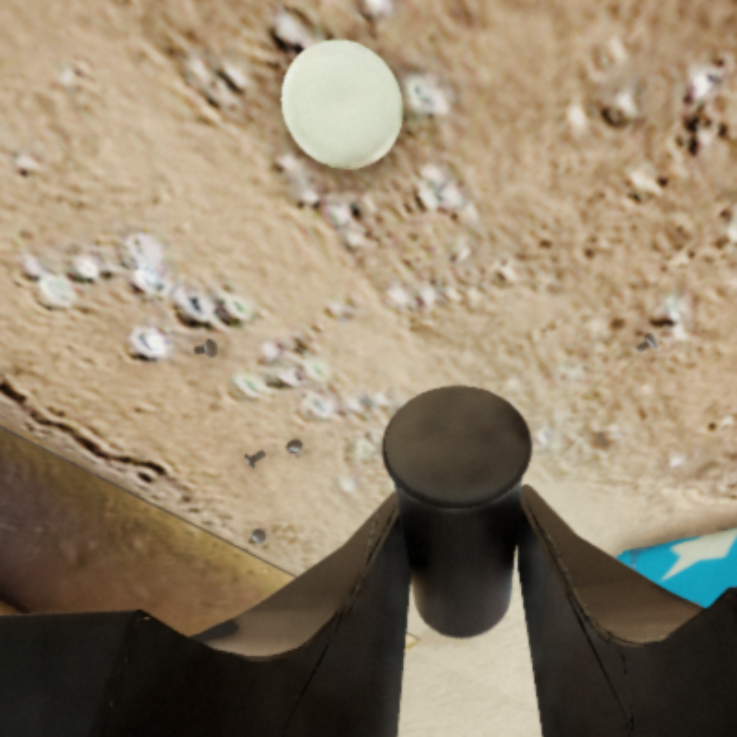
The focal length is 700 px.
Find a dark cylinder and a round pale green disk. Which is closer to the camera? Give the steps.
Dark cylinder: pixel (435, 448), depth: about 11.7 cm
Round pale green disk: pixel (354, 128), depth: about 20.7 cm
Comparison: 11.7 < 20.7
Closer to the camera: dark cylinder
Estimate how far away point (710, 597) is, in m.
0.289
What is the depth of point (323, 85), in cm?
20.0
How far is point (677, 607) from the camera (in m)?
0.080
